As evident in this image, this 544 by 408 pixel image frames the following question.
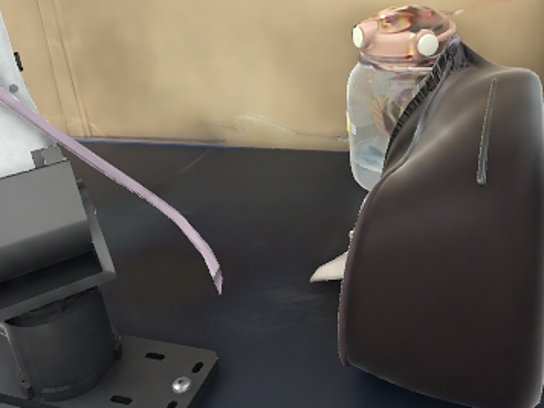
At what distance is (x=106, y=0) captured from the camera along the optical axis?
764mm

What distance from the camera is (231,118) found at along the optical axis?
77.6cm

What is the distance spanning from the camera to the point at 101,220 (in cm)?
64.4

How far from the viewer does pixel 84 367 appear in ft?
1.33

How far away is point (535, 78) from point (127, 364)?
0.34 m

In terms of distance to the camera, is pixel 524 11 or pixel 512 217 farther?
pixel 524 11

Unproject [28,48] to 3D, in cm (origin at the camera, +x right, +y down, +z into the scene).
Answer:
(-35.1, -22.6, 86.7)

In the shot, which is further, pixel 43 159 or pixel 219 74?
pixel 219 74

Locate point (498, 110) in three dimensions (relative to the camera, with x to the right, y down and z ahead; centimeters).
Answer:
(13.5, -5.5, 34.7)

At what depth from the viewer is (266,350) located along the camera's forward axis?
17.18 inches

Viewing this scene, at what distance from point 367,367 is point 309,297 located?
0.13 metres

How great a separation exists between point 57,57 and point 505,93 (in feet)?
2.18

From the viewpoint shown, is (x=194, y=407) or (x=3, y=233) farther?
(x=194, y=407)

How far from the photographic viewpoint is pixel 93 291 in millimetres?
403

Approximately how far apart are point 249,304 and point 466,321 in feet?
0.70

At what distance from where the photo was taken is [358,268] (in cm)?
33.6

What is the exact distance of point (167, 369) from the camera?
418 millimetres
